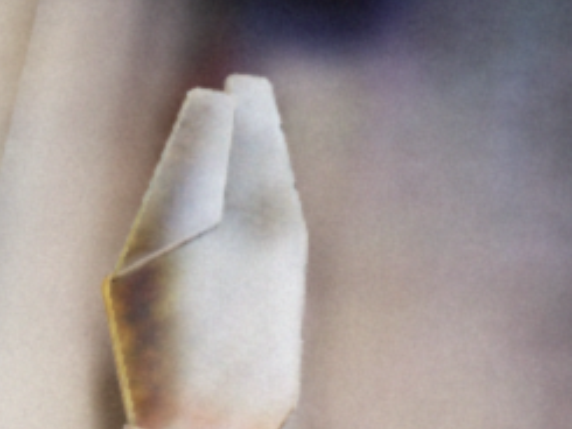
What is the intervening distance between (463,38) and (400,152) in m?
0.03

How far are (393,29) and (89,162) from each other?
6.6cm

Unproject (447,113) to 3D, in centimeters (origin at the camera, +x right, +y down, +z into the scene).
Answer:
(3.0, -1.9, 18.3)

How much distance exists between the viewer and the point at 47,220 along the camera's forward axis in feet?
0.62

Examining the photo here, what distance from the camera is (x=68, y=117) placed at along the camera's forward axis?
0.19 metres

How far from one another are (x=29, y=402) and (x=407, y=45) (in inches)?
3.97

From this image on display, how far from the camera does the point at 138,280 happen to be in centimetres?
15.5

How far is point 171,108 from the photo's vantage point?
191 mm

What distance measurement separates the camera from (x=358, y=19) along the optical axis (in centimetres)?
19.1

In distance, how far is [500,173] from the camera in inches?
7.00

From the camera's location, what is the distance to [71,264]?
185 millimetres

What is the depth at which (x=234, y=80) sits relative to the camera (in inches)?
6.53

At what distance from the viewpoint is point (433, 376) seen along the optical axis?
169 millimetres

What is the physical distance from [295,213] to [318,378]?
0.107ft

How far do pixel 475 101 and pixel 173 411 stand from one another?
0.08 metres

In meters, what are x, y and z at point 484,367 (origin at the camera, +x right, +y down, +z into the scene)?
(0.034, 0.027, 0.169)

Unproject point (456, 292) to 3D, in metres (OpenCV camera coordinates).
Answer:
(0.030, 0.014, 0.173)
